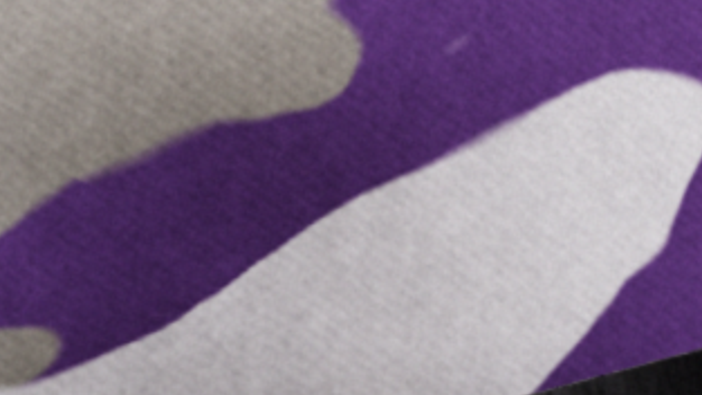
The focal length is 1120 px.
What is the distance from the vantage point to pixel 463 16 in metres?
0.154

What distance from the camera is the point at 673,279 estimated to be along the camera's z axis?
0.527ft

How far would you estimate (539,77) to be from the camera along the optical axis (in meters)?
0.157

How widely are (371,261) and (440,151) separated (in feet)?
0.058

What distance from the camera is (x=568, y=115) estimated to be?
15.8cm

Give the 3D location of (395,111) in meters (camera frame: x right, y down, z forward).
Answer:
(0.006, -0.011, 0.149)

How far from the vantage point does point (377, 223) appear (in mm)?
147

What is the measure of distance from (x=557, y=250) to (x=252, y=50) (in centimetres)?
4.9

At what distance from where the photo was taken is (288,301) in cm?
14.2

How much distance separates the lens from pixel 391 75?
0.149 meters

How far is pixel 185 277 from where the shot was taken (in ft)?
0.451

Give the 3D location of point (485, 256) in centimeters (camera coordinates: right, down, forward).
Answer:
(1.7, 0.8, 15.2)

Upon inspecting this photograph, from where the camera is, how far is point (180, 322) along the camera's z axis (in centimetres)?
13.7

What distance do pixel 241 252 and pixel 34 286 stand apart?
2.6 cm

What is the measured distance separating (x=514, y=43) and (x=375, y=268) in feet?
0.122

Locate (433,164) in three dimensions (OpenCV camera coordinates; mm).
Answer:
(11, -4, 150)
